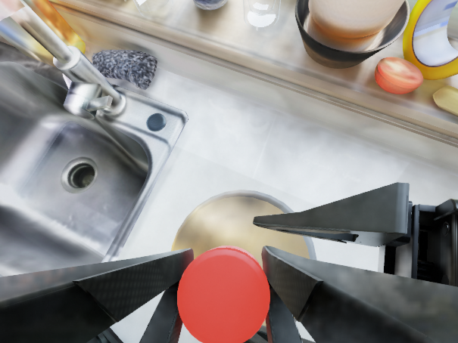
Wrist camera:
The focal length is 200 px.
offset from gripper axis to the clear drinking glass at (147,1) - left 0.148 meters, up 0.289 meters
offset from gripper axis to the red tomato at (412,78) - right 0.239 meters, up 0.148 meters
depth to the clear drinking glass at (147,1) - 0.326 meters
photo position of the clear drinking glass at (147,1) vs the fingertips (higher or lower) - higher
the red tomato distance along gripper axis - 0.222 meters
